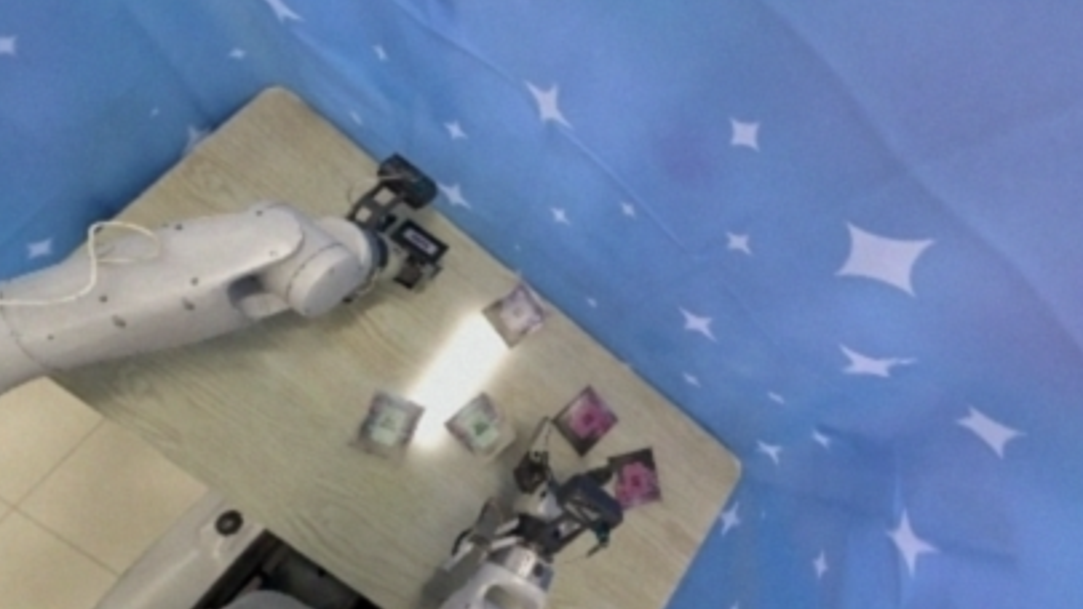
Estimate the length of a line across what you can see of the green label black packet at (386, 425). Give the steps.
Actual size ≈ 9.1 cm
Opposite edges: (374, 455), (400, 396)
Size in the image = √((400 - 374)² + (455 - 396)²) = 64 px
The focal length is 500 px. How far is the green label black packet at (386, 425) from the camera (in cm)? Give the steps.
Distance = focal length · actual size / size in the image = 500 · 9.1 / 64 = 71.1 cm
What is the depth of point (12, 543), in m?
1.170
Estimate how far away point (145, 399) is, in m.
0.662
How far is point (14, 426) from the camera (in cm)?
120.1
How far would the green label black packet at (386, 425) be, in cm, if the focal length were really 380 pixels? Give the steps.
Distance = focal length · actual size / size in the image = 380 · 9.1 / 64 = 54.0 cm
